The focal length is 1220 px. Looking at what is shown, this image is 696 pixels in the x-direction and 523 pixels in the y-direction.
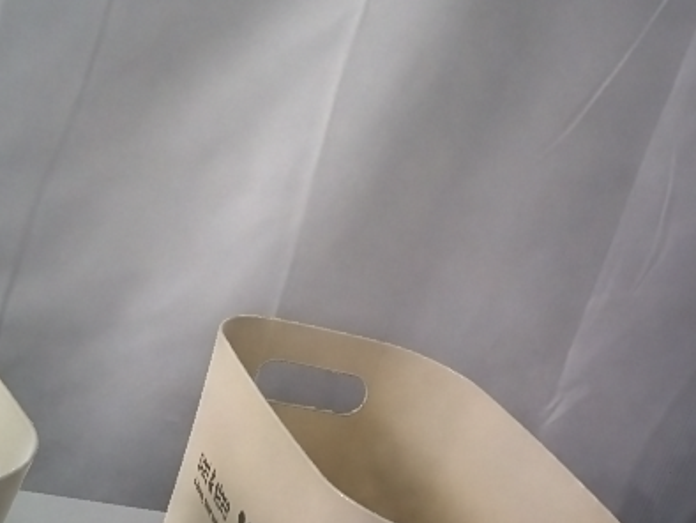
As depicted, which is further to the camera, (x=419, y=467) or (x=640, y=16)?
(x=640, y=16)

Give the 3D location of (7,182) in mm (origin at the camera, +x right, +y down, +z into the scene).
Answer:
(-202, -47, 738)

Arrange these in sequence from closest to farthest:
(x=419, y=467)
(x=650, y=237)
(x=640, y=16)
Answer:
(x=419, y=467) < (x=640, y=16) < (x=650, y=237)

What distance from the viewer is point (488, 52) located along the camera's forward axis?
804 millimetres

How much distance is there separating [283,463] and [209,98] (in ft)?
0.933

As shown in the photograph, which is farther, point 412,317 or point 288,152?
point 412,317

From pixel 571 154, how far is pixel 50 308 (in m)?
0.368

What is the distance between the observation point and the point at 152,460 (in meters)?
0.821

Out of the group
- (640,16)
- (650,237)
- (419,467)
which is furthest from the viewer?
(650,237)

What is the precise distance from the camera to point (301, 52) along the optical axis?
2.530 ft

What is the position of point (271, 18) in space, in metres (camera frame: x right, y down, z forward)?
(-0.047, -0.150, 0.764)

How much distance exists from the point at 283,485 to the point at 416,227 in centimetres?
30.4

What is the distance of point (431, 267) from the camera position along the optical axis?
85.0cm

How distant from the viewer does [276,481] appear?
22.56 inches

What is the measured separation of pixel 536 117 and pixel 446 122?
0.071 meters

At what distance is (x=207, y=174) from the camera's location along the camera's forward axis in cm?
77.8

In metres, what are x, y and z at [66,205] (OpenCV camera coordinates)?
(-0.172, -0.034, 0.757)

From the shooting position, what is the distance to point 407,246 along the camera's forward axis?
83.5cm

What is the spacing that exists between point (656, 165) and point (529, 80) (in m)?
0.131

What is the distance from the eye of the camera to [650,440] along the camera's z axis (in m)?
0.978

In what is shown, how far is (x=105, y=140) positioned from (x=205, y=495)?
0.765ft

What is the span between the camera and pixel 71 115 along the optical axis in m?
0.738
